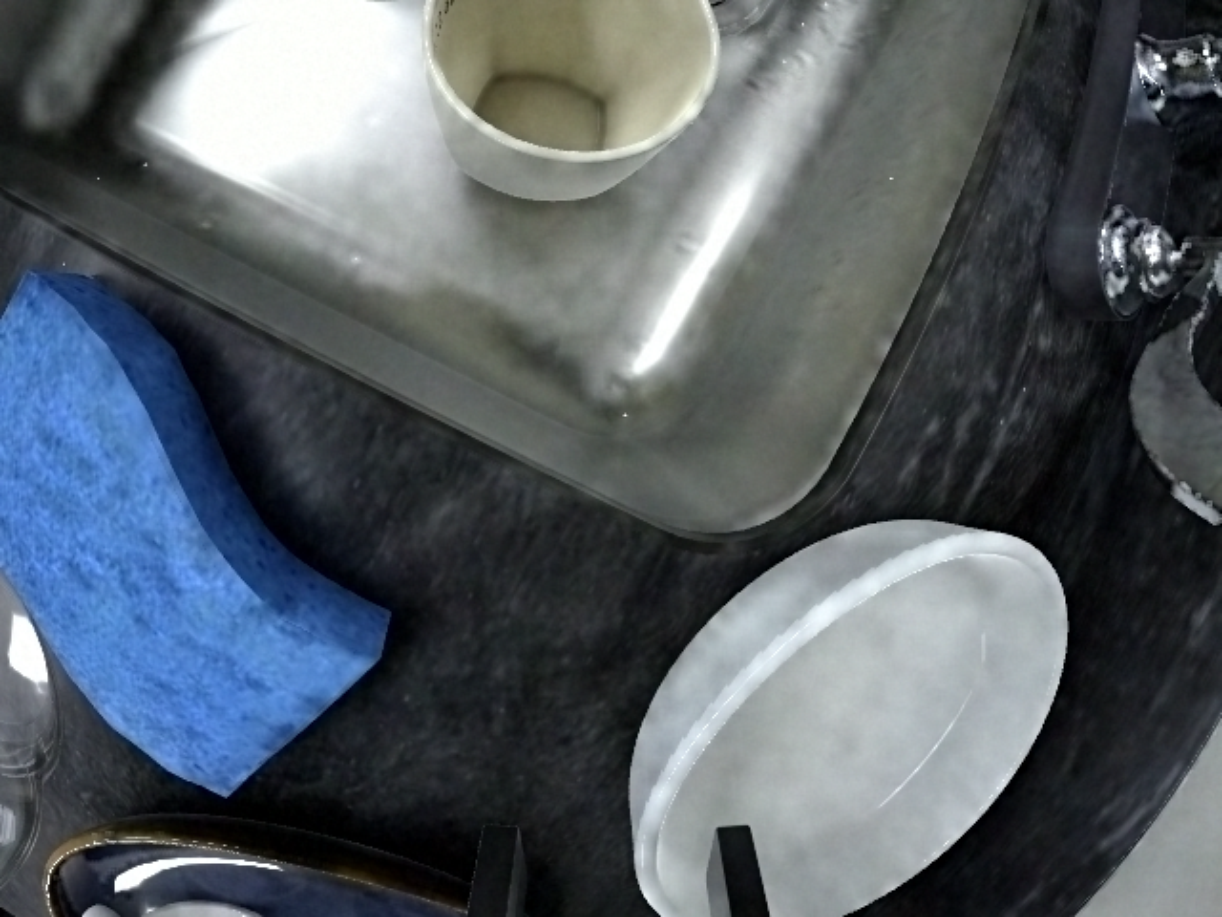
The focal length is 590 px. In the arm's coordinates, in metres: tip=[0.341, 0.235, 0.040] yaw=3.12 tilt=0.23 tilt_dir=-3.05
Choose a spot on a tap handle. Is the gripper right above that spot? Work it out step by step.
Tap handle: at (1167, 377)
Going straight down, the gripper lands at: (572, 708)
Offset right in the picture ≈ 0.137 m
Offset up in the picture ≈ 0.102 m
Picture right, in the arm's axes = (cos(yaw), sin(yaw)) = (cos(3.12), sin(3.12)) = (-1.000, 0.022)
Picture up, in the arm's axes = (-sin(yaw), cos(yaw)) = (-0.022, -1.000)
Move = offset right × picture right + offset up × picture up = 0.137 × (-1.000, 0.022) + 0.102 × (-0.022, -1.000) = (-0.139, -0.099) m
Goal = tip + move = (0.341, 0.235) + (-0.139, -0.099) = (0.202, 0.136) m
Distance to move = √((-0.139)² + (-0.099)²) = 0.171 m
Lined up (within 0.02 m)? 0.171 ≥ 0.02, so no
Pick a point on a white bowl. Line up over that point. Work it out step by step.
White bowl: at (938, 631)
Going straight down, the gripper lands at: (572, 708)
Offset right in the picture ≈ 0.115 m
Offset up in the picture ≈ 0.012 m
Picture right, in the arm's axes = (cos(yaw), sin(yaw)) = (cos(3.12), sin(3.12)) = (-1.000, 0.022)
Picture up, in the arm's axes = (-sin(yaw), cos(yaw)) = (-0.022, -1.000)
Move = offset right × picture right + offset up × picture up = 0.115 × (-1.000, 0.022) + 0.012 × (-0.022, -1.000) = (-0.115, -0.009) m
Goal = tip + move = (0.341, 0.235) + (-0.115, -0.009) = (0.226, 0.226) m
Distance to move = √((-0.115)² + (-0.009)²) = 0.115 m
Lined up to begin with (within 0.02 m)? 0.115 ≥ 0.02, so no
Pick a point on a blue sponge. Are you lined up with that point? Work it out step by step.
Blue sponge: at (212, 650)
Going straight down, the gripper lands at: (572, 708)
Offset right in the picture ≈ -0.084 m
Offset up in the picture ≈ 0.041 m
Picture right, in the arm's axes = (cos(yaw), sin(yaw)) = (cos(3.12), sin(3.12)) = (-1.000, 0.022)
Picture up, in the arm's axes = (-sin(yaw), cos(yaw)) = (-0.022, -1.000)
Move = offset right × picture right + offset up × picture up = -0.084 × (-1.000, 0.022) + 0.041 × (-0.022, -1.000) = (0.083, -0.043) m
Goal = tip + move = (0.341, 0.235) + (0.083, -0.043) = (0.424, 0.192) m
Distance to move = √(0.083² + (-0.043)²) = 0.093 m
Lined up (within 0.02 m)? 0.093 ≥ 0.02, so no
